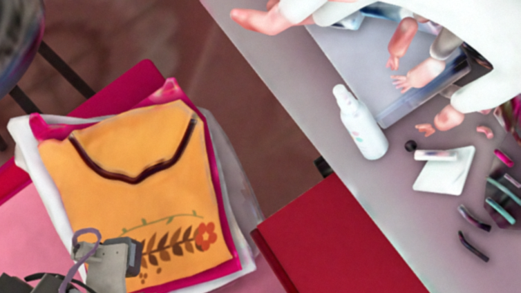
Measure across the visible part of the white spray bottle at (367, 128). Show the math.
Real size ≈ 3.0 cm
Endpoints: (353, 138), (376, 123)
Size in pixels = √((376 - 353)² + (138 - 123)²) = 27 px
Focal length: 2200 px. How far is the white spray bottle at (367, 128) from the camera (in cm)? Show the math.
Depth = focal length · real size / size in pixels = 2200 · 3.0 / 27 = 244.4 cm
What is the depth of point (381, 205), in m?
2.403
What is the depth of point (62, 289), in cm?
229.8
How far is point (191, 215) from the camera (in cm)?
267.5
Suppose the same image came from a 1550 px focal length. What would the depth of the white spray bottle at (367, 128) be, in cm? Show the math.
Depth = focal length · real size / size in pixels = 1550 · 3.0 / 27 = 172.2 cm
